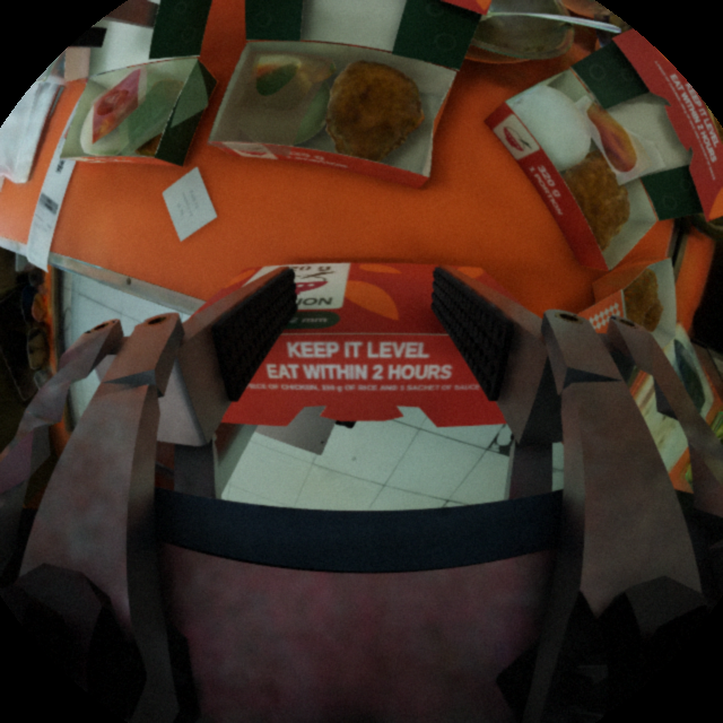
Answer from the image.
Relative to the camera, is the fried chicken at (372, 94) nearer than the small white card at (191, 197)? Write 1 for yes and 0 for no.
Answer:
1
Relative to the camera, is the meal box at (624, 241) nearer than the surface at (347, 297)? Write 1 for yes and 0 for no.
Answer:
0
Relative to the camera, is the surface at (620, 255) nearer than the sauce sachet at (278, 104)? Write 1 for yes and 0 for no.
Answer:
0
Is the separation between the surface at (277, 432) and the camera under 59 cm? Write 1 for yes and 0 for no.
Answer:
0
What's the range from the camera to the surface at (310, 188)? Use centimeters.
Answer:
Maybe 22.9 cm.
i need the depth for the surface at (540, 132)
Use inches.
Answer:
I'd estimate 6.5 in.
